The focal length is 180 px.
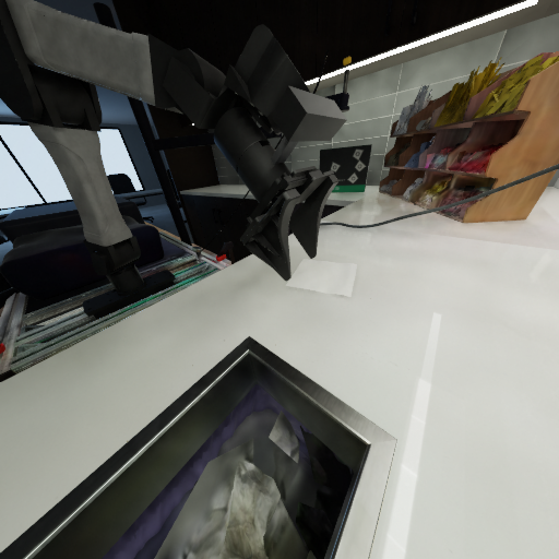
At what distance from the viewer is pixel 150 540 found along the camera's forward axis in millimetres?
316

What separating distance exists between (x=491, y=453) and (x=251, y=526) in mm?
278

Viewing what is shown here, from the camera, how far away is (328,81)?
1.218 meters

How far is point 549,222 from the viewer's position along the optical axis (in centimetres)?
54.2

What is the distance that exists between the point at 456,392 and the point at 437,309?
0.134 meters

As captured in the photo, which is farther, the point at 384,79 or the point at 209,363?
the point at 384,79

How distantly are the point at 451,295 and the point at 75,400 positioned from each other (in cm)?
53.3

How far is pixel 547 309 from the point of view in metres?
0.266

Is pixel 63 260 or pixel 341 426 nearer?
pixel 341 426

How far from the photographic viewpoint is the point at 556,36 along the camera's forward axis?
769 millimetres

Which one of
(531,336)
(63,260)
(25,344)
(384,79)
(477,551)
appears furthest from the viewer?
(384,79)

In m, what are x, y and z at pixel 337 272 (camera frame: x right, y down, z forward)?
(0.123, -0.015, 0.389)

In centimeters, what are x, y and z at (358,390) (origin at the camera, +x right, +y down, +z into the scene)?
(8.3, 11.6, 19.3)

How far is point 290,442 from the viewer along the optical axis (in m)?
0.322

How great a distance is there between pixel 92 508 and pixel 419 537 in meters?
0.235

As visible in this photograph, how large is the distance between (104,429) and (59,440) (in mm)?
39

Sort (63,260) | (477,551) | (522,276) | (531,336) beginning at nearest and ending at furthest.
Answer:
(477,551)
(531,336)
(522,276)
(63,260)

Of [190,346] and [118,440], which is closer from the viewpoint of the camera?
[118,440]

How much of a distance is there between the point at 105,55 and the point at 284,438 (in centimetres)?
58.8

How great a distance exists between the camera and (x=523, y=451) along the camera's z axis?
146mm

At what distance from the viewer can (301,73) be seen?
1.108 metres

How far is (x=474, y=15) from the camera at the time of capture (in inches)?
27.09

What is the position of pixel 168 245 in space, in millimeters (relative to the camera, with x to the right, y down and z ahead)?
(-481, -149, 803)
